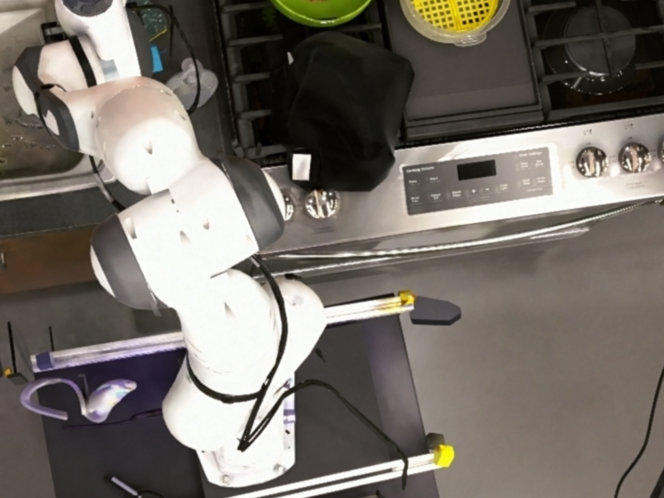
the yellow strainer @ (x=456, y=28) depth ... 7 feet
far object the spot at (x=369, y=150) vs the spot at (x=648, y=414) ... the spot at (x=648, y=414)
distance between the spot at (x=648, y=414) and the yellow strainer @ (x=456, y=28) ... 4 feet
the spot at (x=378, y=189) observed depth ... 7 feet
